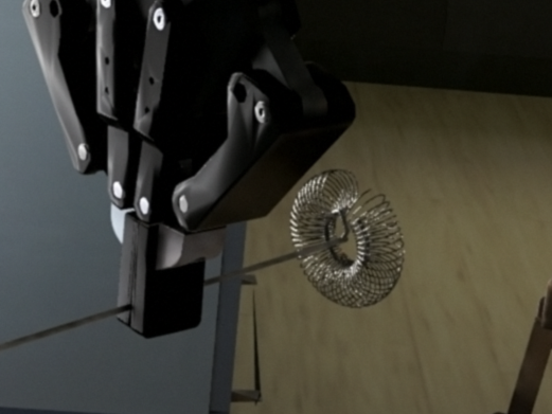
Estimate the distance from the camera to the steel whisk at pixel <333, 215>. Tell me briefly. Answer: 0.610 metres.
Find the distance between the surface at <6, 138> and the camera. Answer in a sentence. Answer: The camera is 1.656 metres from the surface at <6, 138>.
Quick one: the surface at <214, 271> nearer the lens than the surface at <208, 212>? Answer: nope
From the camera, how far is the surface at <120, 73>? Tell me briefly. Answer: Roughly 0.538 metres from the viewpoint.
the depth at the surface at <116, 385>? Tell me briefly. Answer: Somewhere near 1.743 metres.
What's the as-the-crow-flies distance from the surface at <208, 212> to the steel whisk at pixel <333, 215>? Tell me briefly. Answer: Roughly 0.096 metres.
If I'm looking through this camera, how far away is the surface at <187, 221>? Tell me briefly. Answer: Maybe 0.529 metres.
